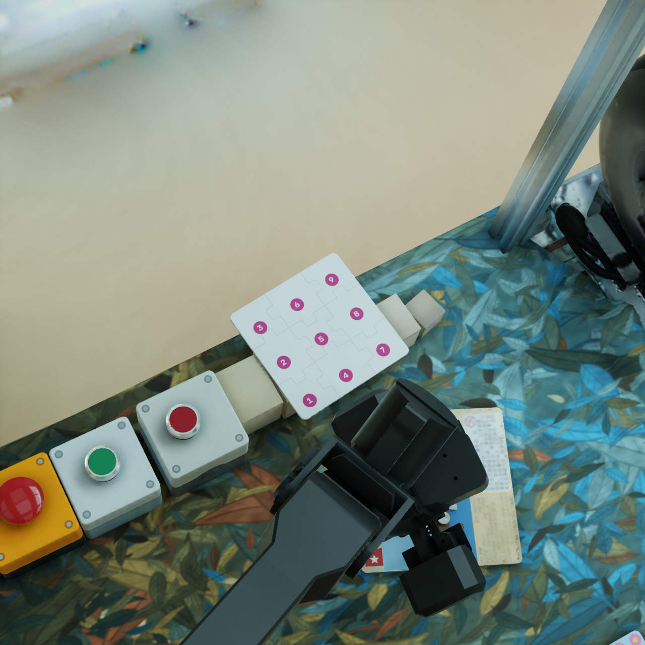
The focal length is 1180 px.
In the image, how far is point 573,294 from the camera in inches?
45.59

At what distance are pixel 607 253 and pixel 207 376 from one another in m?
0.416

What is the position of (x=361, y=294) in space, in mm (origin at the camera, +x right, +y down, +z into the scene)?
(36, -26, 1091)

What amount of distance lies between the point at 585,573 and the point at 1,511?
20.23 inches

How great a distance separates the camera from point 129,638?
1009 millimetres

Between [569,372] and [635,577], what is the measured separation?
0.200 m

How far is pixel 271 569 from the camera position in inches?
30.80

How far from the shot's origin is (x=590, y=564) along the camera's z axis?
1.071 meters

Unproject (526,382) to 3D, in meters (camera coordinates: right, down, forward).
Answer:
(0.194, 0.057, 1.128)

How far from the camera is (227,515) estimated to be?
1051 millimetres

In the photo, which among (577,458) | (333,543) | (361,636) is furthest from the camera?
(577,458)

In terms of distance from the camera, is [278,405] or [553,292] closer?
[278,405]

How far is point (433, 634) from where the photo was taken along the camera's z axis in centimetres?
103.5

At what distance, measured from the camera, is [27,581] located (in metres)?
1.019

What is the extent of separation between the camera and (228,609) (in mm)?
752

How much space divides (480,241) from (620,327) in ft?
0.524

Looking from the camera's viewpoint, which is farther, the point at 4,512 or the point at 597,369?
the point at 597,369

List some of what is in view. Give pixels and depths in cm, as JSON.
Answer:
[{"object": "white numbered puzzle board", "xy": [310, 321], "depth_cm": 107.6}, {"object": "grey red button box", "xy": [178, 433], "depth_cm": 99.3}, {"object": "grey green button box", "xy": [106, 457], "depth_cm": 98.7}]
